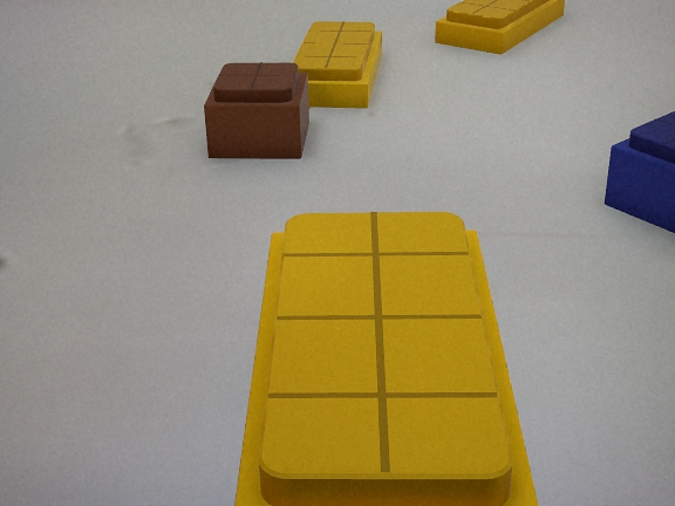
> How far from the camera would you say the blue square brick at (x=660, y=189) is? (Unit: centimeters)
29.5 cm.
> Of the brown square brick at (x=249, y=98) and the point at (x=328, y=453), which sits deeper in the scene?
The brown square brick at (x=249, y=98).
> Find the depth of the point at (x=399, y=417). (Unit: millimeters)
113 mm.
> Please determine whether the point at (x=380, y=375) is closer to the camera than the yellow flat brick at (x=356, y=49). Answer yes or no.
Yes.
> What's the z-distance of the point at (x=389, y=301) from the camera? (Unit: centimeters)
13.4 cm.
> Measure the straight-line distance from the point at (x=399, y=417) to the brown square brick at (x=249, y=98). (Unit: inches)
9.4 in.
